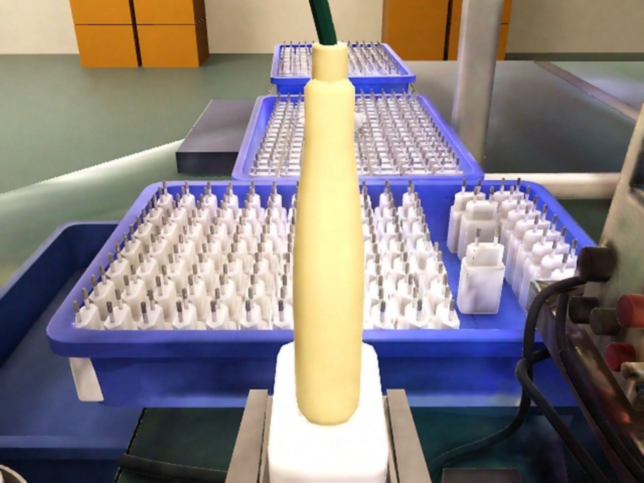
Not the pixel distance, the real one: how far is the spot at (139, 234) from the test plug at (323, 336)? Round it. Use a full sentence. Between the spot at (139, 234) and the test plug at (323, 336), the distance is 21 inches.
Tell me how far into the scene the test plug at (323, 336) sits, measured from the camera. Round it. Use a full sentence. Along the camera's viewing axis, the test plug at (323, 336) is 4 inches out.
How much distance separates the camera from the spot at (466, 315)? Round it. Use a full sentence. The spot at (466, 315) has a depth from the camera of 23 inches.
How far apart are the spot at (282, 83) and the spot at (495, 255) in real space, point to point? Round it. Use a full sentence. Measured in 3D, the distance from the spot at (282, 83) to the spot at (495, 255) is 32 inches.
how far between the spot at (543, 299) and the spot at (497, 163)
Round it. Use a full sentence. The estimated distance from the spot at (497, 163) to the spot at (543, 299) is 27 inches.
